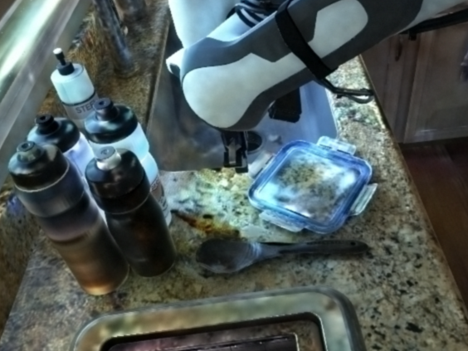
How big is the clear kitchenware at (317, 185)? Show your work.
Physical size: about 20.8 cm
Opposite edges: (248, 196), (370, 177)
Apparent size = sqrt((370 - 248)^2 + (196 - 177)^2) = 123 px
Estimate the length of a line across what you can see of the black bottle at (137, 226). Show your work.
Physical size: about 7.2 cm
Opposite edges: (113, 238), (164, 215)
Apparent size = sqrt((164 - 113)^2 + (238 - 215)^2) = 56 px
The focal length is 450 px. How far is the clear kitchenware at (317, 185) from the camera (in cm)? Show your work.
Depth = focal length * physical size / apparent size = 450 * 20.8 / 123 = 76.1 cm
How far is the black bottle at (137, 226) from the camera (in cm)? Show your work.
Depth = focal length * physical size / apparent size = 450 * 7.2 / 56 = 57.9 cm
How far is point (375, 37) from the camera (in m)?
0.321
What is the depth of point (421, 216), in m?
0.697
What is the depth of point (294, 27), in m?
0.340
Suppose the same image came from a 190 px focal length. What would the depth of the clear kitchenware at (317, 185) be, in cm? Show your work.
Depth = focal length * physical size / apparent size = 190 * 20.8 / 123 = 32.1 cm
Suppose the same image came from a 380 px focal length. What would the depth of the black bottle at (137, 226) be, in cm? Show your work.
Depth = focal length * physical size / apparent size = 380 * 7.2 / 56 = 48.9 cm
